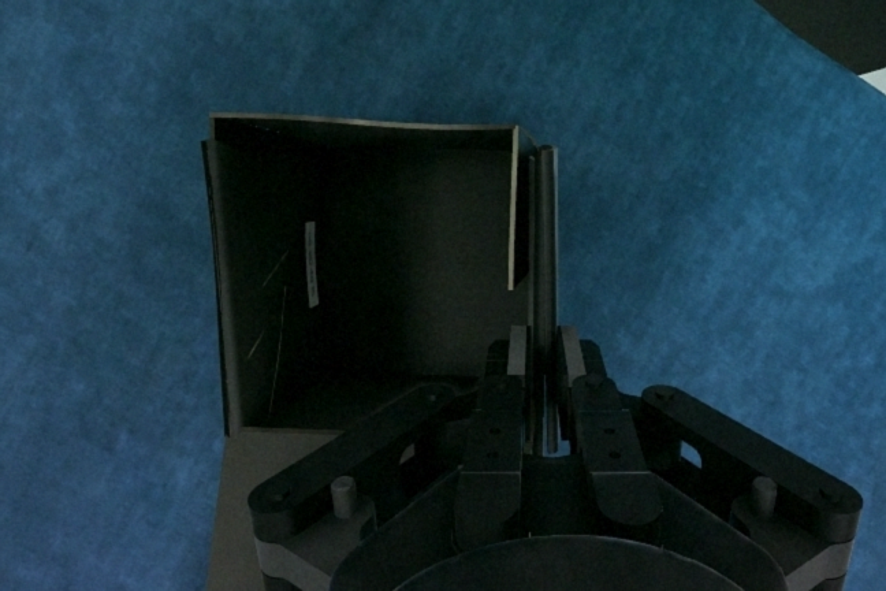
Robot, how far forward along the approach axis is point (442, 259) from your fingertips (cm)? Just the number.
8.2
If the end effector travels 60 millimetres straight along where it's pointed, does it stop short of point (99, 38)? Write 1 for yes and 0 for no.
1
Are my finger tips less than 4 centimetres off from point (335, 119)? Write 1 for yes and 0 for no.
0
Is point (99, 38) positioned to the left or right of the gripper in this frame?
left
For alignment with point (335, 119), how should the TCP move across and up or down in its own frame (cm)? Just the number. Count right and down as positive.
[-6.4, -7.6]
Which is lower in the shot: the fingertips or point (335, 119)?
the fingertips
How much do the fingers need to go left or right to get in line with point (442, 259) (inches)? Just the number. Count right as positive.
-1.7
